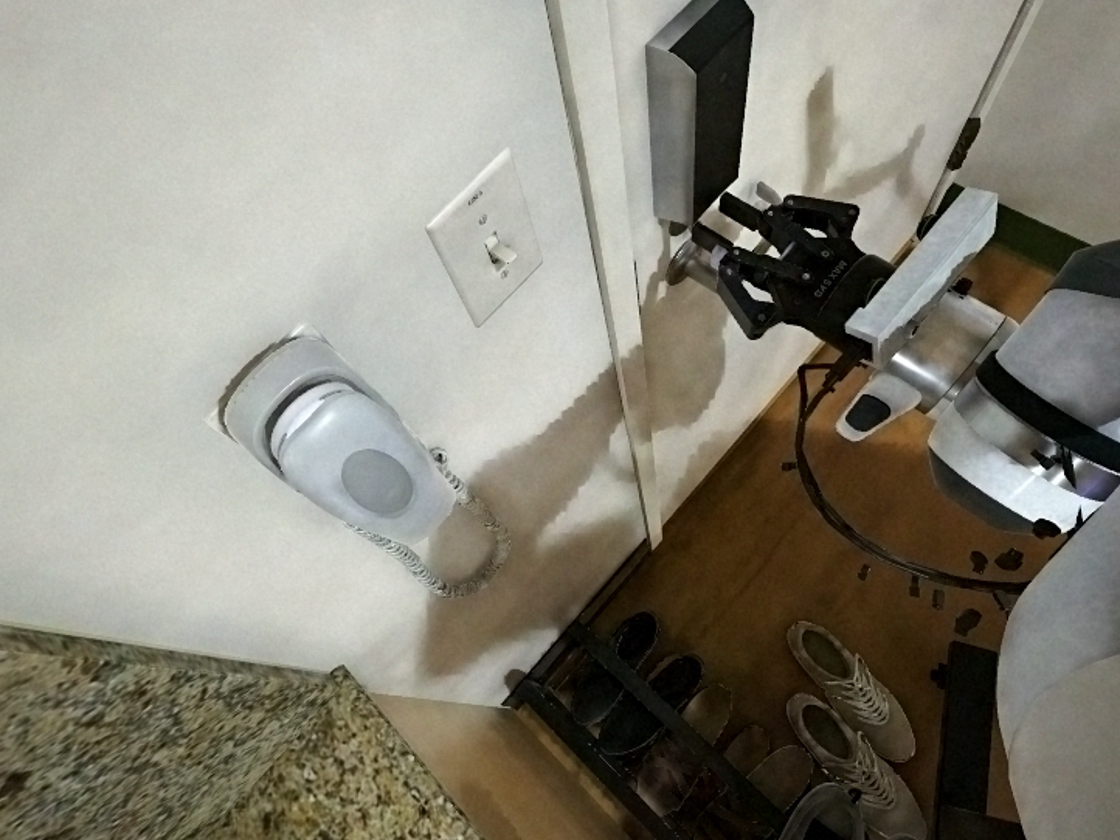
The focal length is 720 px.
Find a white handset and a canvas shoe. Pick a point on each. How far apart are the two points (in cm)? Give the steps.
White handset: at (351, 468), depth ≈ 33.6 cm
Canvas shoe: at (883, 719), depth ≈ 125.0 cm
Difference across the image ≈ 90.7 cm
Depth difference = 125.0 - 33.6 = 91.4 cm
Distance = √(difference across the image² + depth difference²) = √(90.7² + 91.4²) = 128.8 cm
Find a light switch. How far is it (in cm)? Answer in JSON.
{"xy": [456, 241], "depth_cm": 42.8}
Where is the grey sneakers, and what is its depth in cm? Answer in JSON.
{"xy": [824, 837], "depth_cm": 95.2}
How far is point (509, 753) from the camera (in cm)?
108.9
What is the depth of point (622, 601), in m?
1.480
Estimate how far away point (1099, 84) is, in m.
1.233
